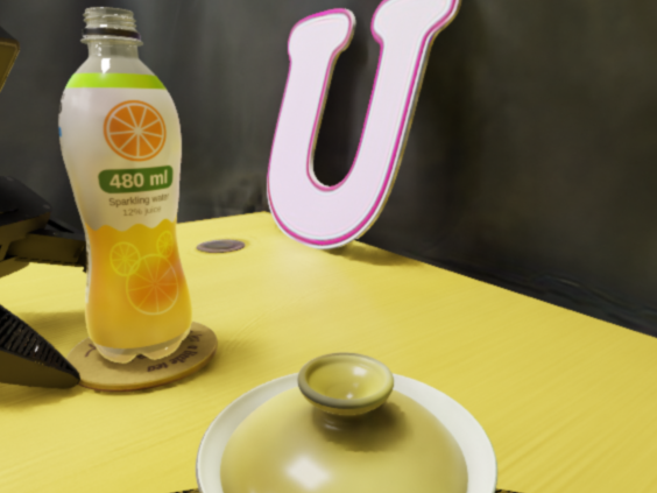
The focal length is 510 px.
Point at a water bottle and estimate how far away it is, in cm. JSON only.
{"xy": [126, 191], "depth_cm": 28.3}
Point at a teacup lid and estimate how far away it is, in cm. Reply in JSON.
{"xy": [367, 465], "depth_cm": 14.0}
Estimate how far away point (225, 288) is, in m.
0.467
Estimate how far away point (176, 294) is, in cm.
31.6
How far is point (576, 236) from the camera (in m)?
0.488
